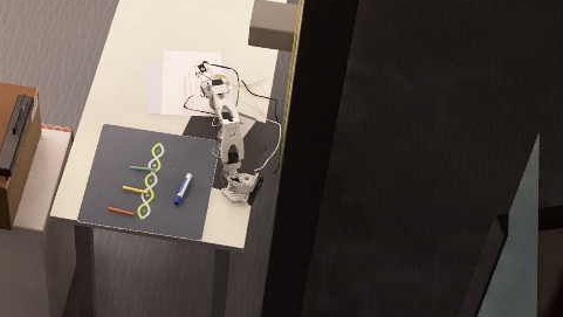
Prompt: Can you tell me whether the point at (143, 229) or the point at (412, 209) is closer to the camera?
Response: point at (143, 229)

Prompt: What's the distance to the pale lavender paper sheet at pixel (153, 77) from the camera position? Use meters.
Response: 4.50

Prompt: Of the point at (213, 61) and the point at (417, 69), which one is farther from the camera?
Response: point at (417, 69)

